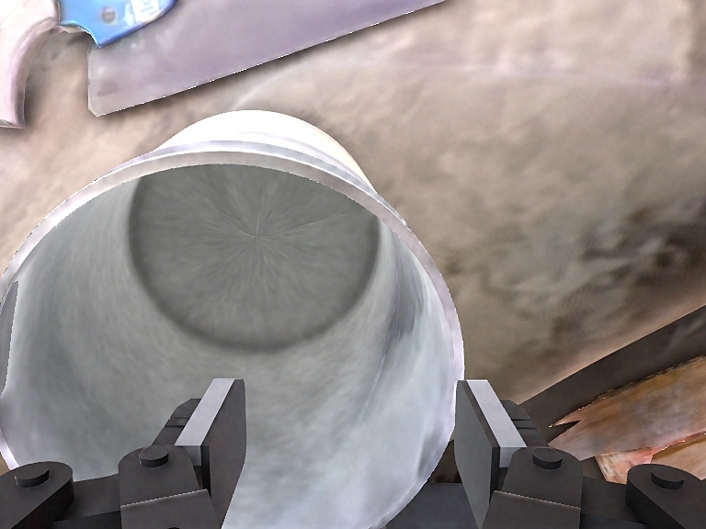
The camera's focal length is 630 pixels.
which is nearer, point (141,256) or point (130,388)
Point (130,388).
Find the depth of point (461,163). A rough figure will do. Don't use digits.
Forty-three centimetres.
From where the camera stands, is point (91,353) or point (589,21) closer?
Point (91,353).
